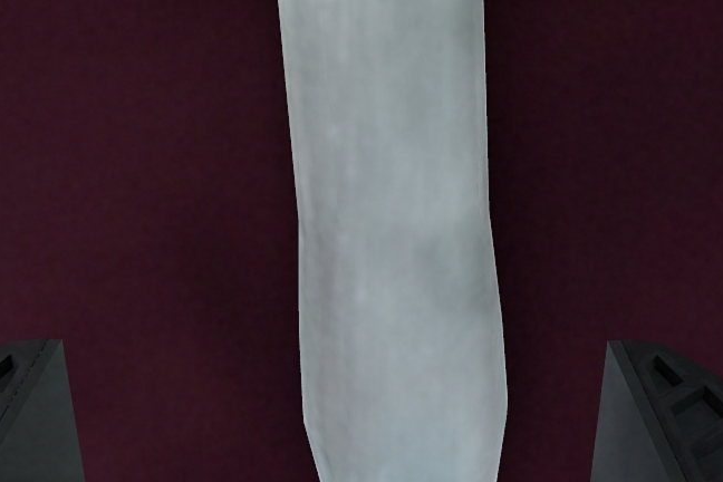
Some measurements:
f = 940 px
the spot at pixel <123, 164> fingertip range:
2.8 in
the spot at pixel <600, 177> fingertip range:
2.8 in
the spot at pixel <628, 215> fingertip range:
2.9 in
